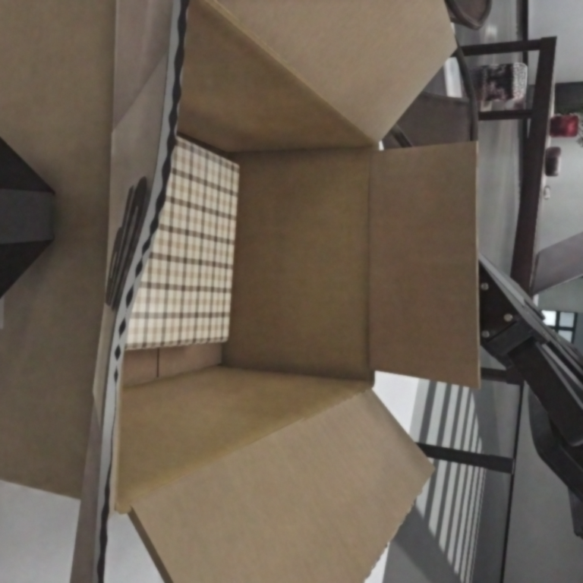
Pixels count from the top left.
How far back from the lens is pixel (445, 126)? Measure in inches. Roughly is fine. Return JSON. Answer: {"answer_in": 72}
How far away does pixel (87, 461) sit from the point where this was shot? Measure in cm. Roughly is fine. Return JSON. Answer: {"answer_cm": 11}
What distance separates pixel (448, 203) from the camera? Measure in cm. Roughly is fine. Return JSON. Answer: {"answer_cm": 31}
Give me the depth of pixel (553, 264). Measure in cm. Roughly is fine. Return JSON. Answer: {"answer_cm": 162}
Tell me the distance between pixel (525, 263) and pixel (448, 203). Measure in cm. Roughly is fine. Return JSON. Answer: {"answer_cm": 140}
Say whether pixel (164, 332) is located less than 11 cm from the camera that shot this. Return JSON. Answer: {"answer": false}
